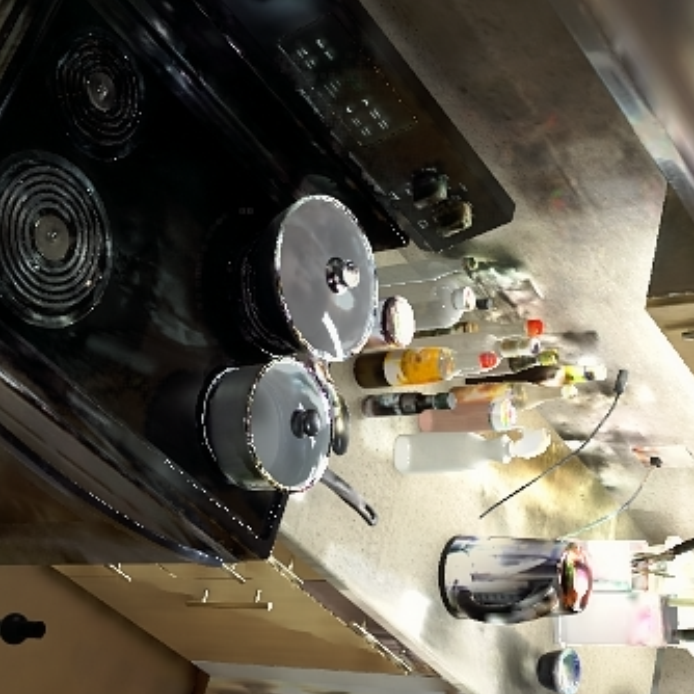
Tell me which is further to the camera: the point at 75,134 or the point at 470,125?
the point at 470,125

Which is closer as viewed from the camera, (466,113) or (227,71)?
(227,71)

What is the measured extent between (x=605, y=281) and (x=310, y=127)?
0.657 meters

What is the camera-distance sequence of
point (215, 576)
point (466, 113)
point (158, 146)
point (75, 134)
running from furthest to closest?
point (215, 576) > point (466, 113) > point (158, 146) > point (75, 134)

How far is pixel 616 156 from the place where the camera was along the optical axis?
7.271ft

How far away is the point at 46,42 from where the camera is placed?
1.868 m

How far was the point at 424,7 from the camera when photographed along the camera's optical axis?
204.3 cm

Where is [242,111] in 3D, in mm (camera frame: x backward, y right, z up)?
(-2148, -161, 363)

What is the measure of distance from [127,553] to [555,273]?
2.955 ft

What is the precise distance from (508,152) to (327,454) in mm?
580

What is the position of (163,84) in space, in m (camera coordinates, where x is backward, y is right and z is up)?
(-2.048, -0.270, 0.387)

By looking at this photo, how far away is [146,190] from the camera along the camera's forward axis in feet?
6.553

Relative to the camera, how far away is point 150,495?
2016 millimetres

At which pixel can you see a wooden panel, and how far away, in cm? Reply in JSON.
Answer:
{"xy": [169, 616], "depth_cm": 289.6}

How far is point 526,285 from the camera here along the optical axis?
2.585 m

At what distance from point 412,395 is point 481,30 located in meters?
0.651

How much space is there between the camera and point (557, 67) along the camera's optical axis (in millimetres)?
2079

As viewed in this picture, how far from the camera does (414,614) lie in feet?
8.309
